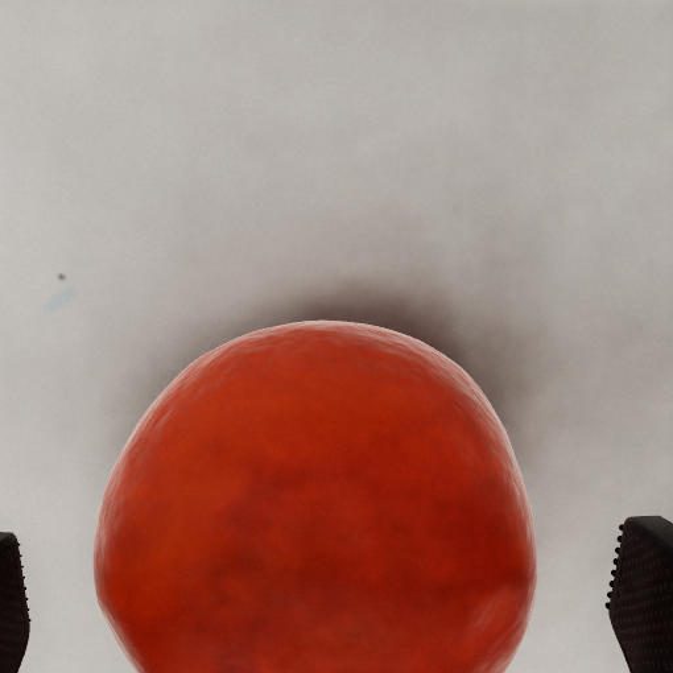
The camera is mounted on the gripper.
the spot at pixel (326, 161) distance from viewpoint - 13.3 cm.
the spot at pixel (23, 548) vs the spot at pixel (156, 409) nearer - The spot at pixel (156, 409).
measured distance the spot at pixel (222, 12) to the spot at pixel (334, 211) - 4.0 cm.
